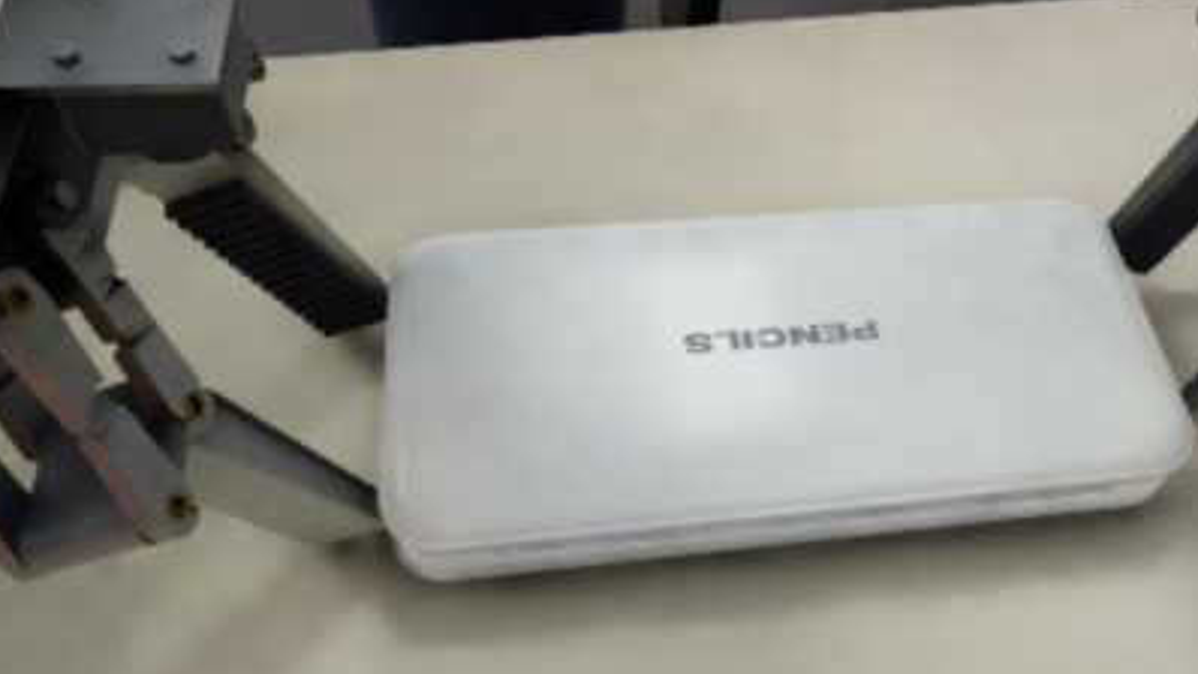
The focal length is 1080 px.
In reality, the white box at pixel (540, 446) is 8.7 centimetres wide.
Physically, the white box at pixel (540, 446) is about 19.8 centimetres in length.
